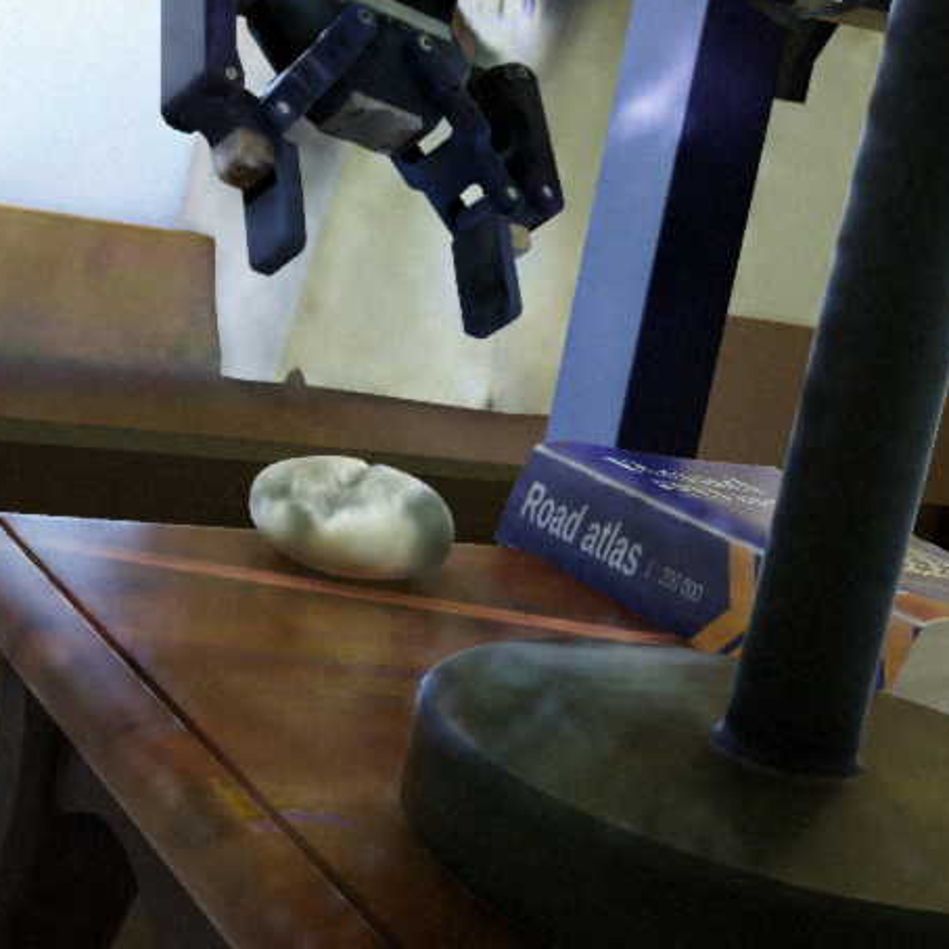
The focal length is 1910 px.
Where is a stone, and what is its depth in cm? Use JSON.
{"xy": [333, 515], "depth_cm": 53.4}
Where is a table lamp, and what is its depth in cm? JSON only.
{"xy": [835, 807], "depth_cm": 34.7}
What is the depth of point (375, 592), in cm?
53.8
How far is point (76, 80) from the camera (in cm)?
119.5
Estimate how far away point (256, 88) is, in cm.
121.2
